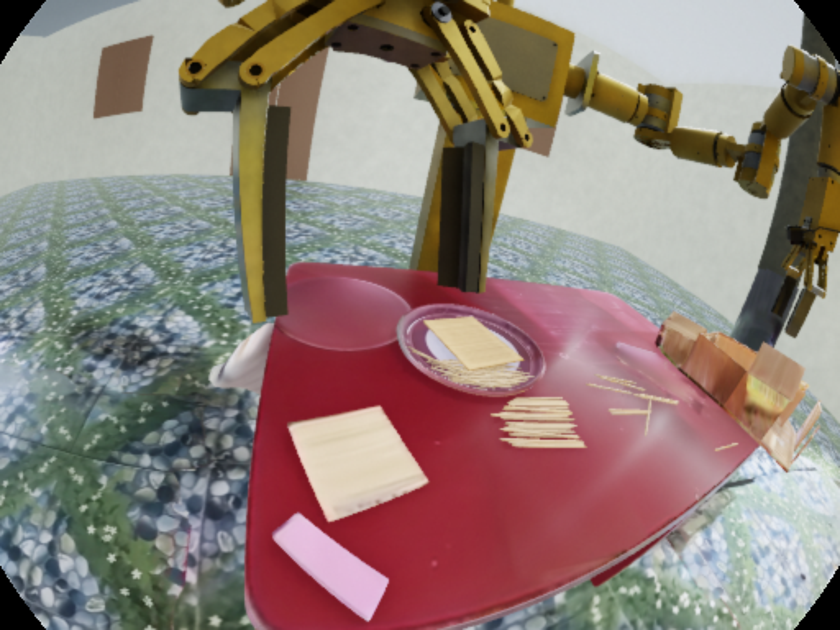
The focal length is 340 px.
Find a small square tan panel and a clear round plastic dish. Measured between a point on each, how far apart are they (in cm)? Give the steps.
Small square tan panel: pixel (342, 474), depth ≈ 16.9 cm
Clear round plastic dish: pixel (415, 338), depth ≈ 31.6 cm
Difference across the image ≈ 7.7 cm
Depth difference = 31.6 − 16.9 = 14.7 cm
Distance = √(difference across the image² + depth difference²) = √(7.7² + 14.7²) = 16.6 cm
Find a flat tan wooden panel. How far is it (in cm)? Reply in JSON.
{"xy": [455, 333], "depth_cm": 33.1}
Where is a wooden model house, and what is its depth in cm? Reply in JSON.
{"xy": [737, 378], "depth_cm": 28.7}
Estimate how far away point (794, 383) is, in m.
0.22
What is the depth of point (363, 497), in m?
0.16
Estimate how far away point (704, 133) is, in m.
0.47
